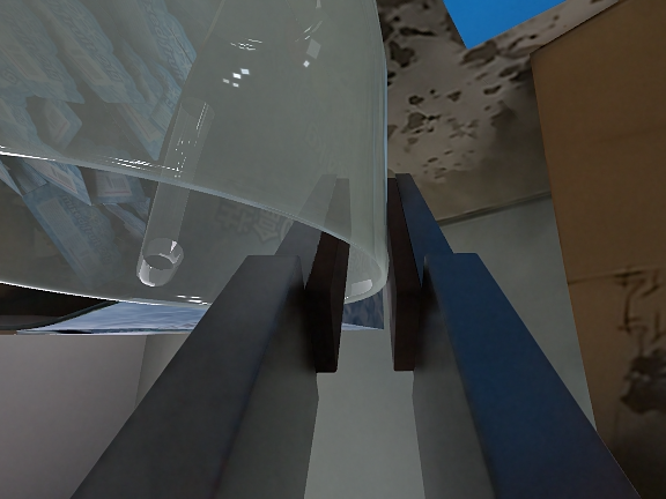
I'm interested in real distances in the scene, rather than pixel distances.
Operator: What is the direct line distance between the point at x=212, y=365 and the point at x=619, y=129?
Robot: 40.6cm.
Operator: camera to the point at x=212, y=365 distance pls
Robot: 2.5cm.
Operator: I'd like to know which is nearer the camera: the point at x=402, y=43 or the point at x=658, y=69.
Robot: The point at x=658, y=69.
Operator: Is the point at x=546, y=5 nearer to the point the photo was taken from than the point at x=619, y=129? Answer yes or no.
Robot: Yes.
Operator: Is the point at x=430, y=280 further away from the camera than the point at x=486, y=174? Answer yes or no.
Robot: No.
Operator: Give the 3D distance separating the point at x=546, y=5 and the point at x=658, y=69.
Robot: 23.0cm.
